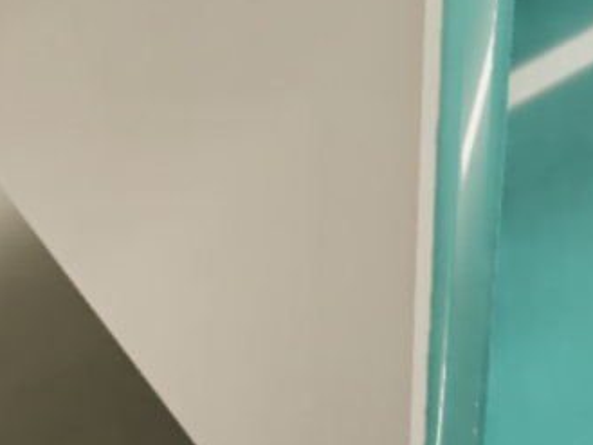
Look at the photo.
1. Depth of the spot at [491, 83] from the viewer? Give it in cm. Reply in plain English.
The depth is 6.7 cm.
2. How far does the spot at [554, 249] lie from the point of view of this shot? Give it in cm. Reply in plain English.
It's roughly 17.4 cm from the lens.
3. What distance is the spot at [321, 119] from the camera at? Give it in cm. Reply in plain English.
It's roughly 16.9 cm from the lens.
4. Where along the depth axis is the spot at [325, 406], counting from the camera? Give it in cm. Reply in plain English.
The depth is 18.8 cm.
